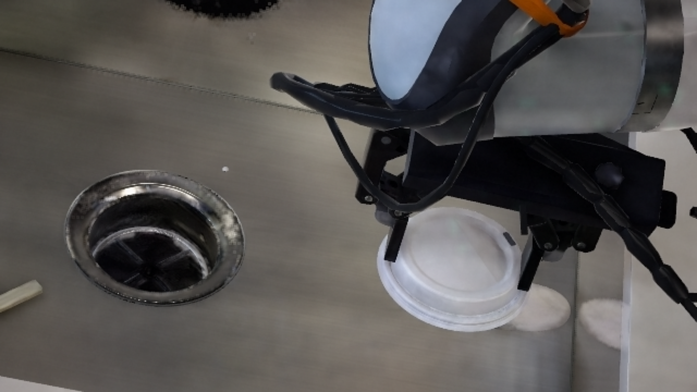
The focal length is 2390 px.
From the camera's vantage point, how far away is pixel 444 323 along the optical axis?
1.385m

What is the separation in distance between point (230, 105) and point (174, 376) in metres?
0.245

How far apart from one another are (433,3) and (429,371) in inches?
19.45

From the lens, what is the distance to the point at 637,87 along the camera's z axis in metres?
1.119

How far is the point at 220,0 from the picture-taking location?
161.0 centimetres

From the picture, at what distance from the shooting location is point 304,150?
1651 millimetres

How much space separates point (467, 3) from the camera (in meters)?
1.059

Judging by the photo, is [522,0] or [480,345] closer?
[522,0]

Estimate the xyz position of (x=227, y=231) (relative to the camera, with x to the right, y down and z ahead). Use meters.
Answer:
(-0.081, 0.024, 1.591)

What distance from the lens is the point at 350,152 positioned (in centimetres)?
119.1

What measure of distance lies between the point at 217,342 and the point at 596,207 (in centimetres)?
38.8

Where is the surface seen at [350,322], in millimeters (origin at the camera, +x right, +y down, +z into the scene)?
(1, 82, 1553)

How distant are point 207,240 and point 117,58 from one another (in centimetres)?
14.9

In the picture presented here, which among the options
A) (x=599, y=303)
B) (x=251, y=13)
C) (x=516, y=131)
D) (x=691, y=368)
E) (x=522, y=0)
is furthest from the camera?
(x=251, y=13)

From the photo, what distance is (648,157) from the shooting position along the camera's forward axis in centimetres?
123.8

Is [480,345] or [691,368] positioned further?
[480,345]

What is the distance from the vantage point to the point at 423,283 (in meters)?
1.382
